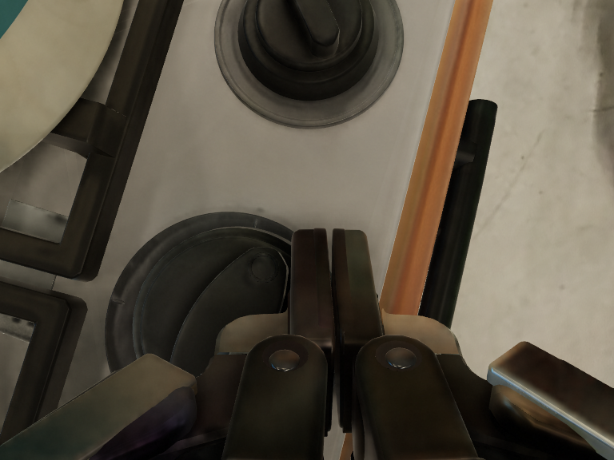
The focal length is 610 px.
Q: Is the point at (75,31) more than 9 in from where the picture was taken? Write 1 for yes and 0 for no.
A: 0
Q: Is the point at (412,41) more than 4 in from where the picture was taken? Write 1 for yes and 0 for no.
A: 1
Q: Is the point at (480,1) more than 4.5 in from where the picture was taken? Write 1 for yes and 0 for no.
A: 1
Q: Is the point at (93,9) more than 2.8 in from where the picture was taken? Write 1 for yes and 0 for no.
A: 1
